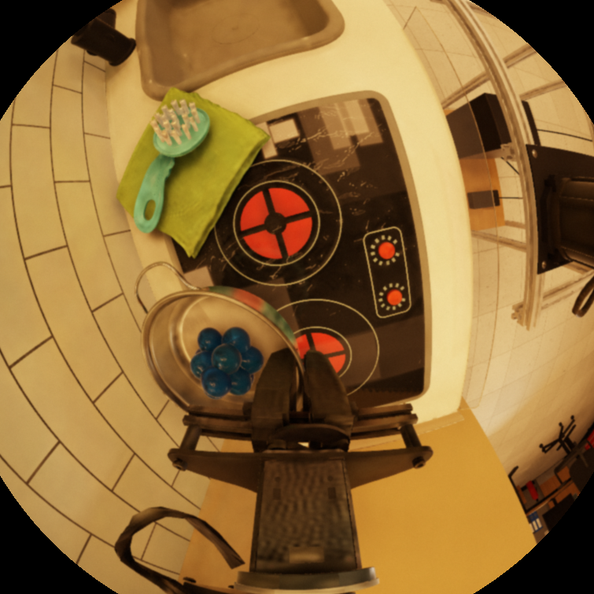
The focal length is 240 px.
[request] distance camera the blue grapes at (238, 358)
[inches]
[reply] 4.8
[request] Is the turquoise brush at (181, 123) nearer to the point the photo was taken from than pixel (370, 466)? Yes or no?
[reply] no
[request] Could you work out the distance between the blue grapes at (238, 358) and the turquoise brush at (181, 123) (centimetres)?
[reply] 15.8
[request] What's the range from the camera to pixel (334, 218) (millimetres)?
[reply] 156
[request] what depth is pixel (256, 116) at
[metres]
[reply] 0.135
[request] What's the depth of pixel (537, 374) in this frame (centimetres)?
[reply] 99.4
